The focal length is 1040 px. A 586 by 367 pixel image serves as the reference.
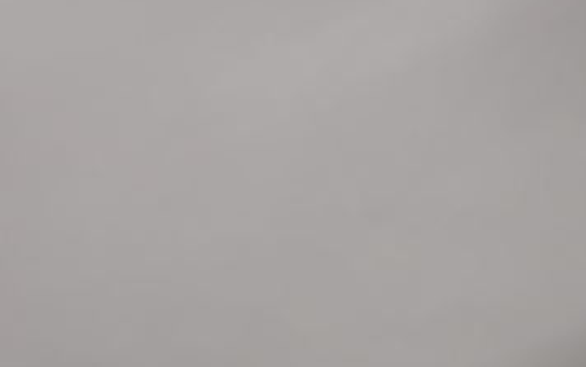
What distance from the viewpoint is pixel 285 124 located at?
0.692 ft

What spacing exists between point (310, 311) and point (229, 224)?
27 mm

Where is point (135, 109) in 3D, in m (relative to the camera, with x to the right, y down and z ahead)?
(-0.035, -0.016, 0.227)

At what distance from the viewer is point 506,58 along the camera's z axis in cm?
20.2

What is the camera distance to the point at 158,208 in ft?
0.687

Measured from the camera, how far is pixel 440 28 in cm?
21.2

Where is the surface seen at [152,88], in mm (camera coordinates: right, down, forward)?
(-31, -21, 229)

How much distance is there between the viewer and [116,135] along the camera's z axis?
224 millimetres

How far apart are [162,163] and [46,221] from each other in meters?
0.027

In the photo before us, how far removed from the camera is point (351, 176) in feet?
0.651

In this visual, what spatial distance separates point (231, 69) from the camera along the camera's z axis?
0.224 meters

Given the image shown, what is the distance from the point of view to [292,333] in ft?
0.604

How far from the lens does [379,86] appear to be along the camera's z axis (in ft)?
0.684

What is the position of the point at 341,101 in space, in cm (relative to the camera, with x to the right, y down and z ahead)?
(1.0, -1.7, 20.9)
